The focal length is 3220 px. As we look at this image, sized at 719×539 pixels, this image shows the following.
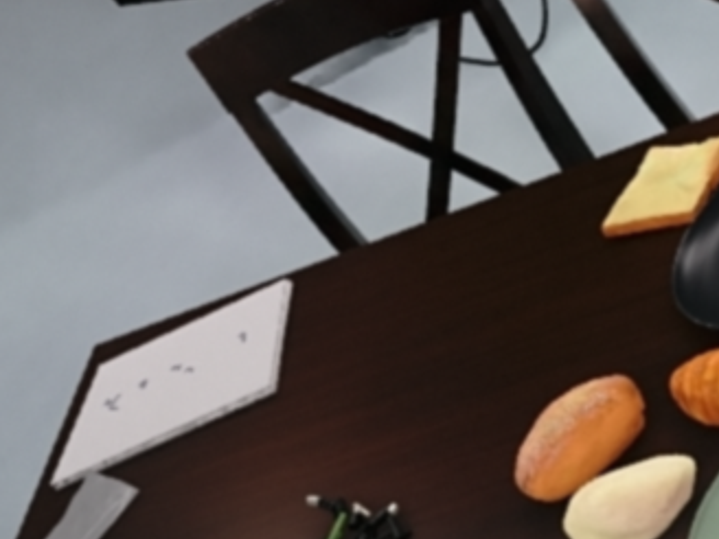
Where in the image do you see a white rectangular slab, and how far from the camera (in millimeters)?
(126, 421), 3498 millimeters

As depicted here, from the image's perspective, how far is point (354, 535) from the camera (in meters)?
3.09

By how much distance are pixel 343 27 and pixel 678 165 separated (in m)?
0.62

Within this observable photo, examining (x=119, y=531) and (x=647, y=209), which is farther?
(x=119, y=531)

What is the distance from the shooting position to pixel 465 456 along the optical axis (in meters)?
3.06

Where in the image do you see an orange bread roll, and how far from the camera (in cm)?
(575, 461), 288.7 cm

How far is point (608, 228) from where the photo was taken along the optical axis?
315.5 centimetres

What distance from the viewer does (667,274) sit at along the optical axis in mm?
3059

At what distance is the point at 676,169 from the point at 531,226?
0.623 feet

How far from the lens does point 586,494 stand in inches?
110.24

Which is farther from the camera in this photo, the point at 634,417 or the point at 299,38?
the point at 299,38

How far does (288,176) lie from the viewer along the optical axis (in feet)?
12.33

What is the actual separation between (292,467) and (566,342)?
0.33m

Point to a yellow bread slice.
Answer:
(691,176)

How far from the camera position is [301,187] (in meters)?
3.76

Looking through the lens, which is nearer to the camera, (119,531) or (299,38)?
(119,531)

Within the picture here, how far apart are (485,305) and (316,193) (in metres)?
0.58

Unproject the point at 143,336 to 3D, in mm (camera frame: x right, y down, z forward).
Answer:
(-242, 75, 3627)

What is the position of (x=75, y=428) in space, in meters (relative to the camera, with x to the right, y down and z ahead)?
(-0.312, 0.174, 3.558)

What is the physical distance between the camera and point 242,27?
368.8 centimetres
